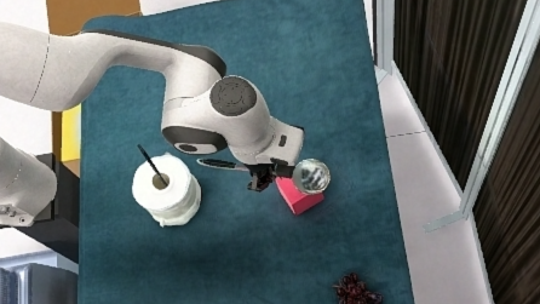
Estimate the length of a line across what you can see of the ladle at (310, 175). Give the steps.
True span ≈ 7.1 cm
Endpoints: (310, 158), (310, 194)
Span in pixels = 194 − 158 = 36 px
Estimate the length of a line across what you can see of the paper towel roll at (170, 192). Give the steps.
True span ≈ 15.9 cm
Endpoints: (142, 164), (193, 215)
Span in pixels = √((193 − 142)² + (215 − 164)²) = 72 px
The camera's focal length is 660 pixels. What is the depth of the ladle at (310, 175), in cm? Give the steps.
Distance from the camera = focal length × true span ÷ span in pixels = 660 × 7.1 ÷ 36 = 130.2 cm
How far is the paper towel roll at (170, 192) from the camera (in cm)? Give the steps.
Distance from the camera = focal length × true span ÷ span in pixels = 660 × 15.9 ÷ 72 = 145.8 cm
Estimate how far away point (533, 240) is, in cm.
137.0
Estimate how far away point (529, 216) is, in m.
1.37
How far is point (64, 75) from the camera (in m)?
0.94
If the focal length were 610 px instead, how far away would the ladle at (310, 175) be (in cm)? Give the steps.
Distance from the camera = focal length × true span ÷ span in pixels = 610 × 7.1 ÷ 36 = 120.3 cm
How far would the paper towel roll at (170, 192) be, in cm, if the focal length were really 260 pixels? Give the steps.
Distance from the camera = focal length × true span ÷ span in pixels = 260 × 15.9 ÷ 72 = 57.4 cm
